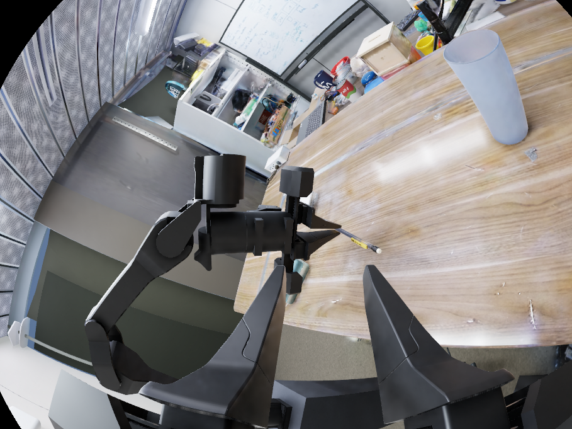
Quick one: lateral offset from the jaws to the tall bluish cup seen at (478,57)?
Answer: right by 9.3 in
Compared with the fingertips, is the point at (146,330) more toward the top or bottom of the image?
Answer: bottom
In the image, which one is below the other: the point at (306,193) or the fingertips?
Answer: the fingertips
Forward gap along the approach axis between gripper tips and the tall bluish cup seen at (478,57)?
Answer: 10.1 in
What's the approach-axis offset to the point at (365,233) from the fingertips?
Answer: 11.2 in
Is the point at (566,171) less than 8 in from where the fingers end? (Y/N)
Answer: N
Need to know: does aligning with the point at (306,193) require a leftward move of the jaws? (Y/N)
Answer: Y
